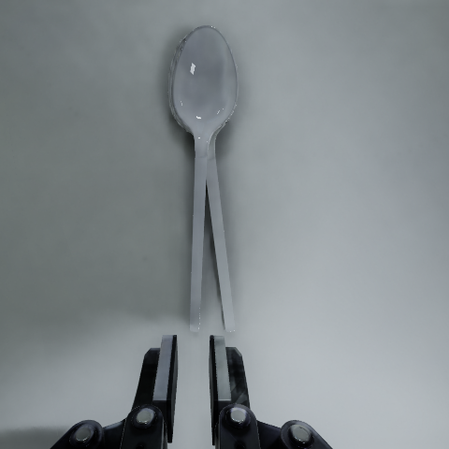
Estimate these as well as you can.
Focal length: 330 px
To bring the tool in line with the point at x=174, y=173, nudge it left.
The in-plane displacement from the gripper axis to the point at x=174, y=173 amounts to 1 centimeter left and 7 centimeters up.
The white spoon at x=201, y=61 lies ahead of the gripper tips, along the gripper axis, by 8 centimeters.
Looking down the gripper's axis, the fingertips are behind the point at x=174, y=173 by 7 centimeters.
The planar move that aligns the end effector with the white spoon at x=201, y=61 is 0 centimeters right and 13 centimeters up.
